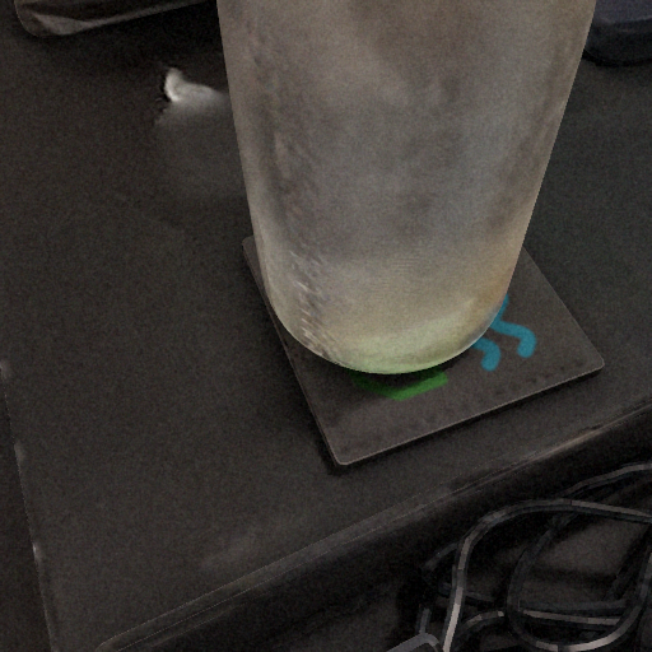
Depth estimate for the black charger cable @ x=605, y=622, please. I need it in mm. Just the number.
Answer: 150
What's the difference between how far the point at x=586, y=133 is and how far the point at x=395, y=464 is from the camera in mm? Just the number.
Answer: 70
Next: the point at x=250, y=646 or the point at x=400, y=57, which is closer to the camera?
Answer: point at x=400, y=57
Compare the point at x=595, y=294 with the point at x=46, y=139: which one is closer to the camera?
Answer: point at x=595, y=294
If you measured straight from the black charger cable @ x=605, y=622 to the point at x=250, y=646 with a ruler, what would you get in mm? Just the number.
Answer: 78
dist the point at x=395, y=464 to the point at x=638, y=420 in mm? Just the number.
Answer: 65
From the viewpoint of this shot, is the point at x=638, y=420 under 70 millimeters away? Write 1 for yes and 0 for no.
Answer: 0
